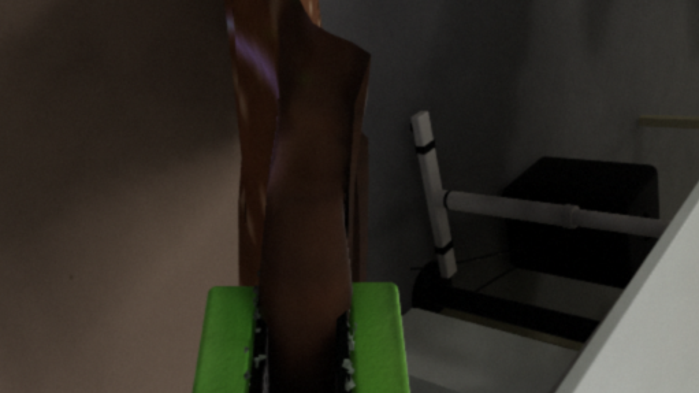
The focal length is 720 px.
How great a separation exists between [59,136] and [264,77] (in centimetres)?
23.8

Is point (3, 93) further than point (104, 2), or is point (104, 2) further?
point (104, 2)

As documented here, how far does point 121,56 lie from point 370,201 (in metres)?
1.607

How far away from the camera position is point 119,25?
364 mm

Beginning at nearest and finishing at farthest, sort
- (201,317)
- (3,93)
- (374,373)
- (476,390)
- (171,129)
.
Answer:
(374,373) → (3,93) → (171,129) → (201,317) → (476,390)

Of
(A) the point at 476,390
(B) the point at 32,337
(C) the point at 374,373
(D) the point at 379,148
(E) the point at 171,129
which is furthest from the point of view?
(D) the point at 379,148

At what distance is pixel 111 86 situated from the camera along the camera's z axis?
1.195ft

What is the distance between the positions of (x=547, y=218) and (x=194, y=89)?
1609 millimetres

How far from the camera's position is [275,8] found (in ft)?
0.403

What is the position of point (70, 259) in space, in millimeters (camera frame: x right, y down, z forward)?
(-141, 32, 358)

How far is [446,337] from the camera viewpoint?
2.002 metres

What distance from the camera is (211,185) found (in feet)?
1.380

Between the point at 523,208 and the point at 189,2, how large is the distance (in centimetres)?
164.2

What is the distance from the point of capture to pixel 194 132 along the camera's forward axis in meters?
0.407

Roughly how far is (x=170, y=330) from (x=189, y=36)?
167 millimetres

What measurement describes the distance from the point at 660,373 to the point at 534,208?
83.4cm

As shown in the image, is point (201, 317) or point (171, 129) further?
point (201, 317)

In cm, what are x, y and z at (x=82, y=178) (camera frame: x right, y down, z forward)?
(-13.4, -0.9, 35.8)

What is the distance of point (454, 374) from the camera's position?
1.853 metres

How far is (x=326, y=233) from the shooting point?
0.092 m

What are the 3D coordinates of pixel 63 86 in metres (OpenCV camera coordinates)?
(-0.139, -0.053, 0.345)

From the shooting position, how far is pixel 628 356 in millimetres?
1004

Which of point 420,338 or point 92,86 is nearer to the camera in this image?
point 92,86
